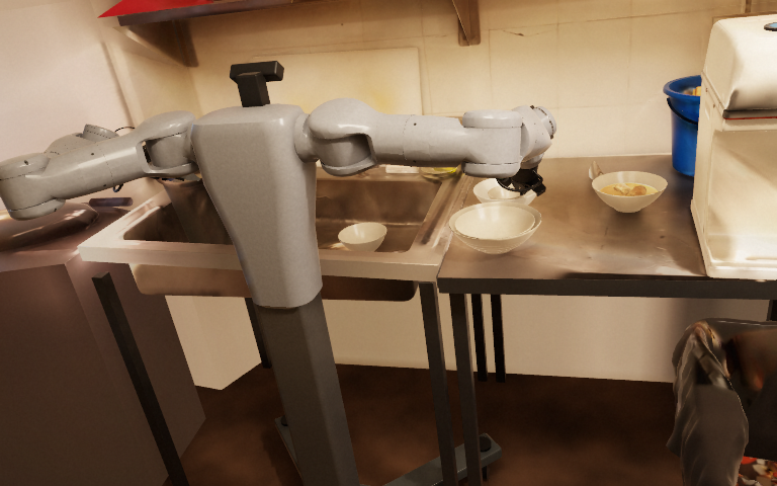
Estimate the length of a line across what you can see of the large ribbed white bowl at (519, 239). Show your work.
True size: about 20.2 cm
Edges: (449, 227), (537, 227)
Apparent size = 537 - 449 = 88 px
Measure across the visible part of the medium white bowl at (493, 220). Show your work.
True size: about 18.4 cm
Edges: (455, 222), (535, 222)
Apparent size = 535 - 455 = 80 px
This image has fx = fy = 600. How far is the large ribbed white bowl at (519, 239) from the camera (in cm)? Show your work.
Depth = focal length * true size / apparent size = 600 * 20.2 / 88 = 137.7 cm
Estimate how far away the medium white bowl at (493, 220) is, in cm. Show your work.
Depth = focal length * true size / apparent size = 600 * 18.4 / 80 = 138.0 cm
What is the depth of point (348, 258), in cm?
143.4
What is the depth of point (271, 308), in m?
1.33
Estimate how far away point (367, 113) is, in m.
1.10
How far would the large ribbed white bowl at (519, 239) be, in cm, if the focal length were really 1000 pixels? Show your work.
Depth = focal length * true size / apparent size = 1000 * 20.2 / 88 = 229.5 cm
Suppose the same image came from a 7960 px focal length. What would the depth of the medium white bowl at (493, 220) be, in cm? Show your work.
Depth = focal length * true size / apparent size = 7960 * 18.4 / 80 = 1830.8 cm
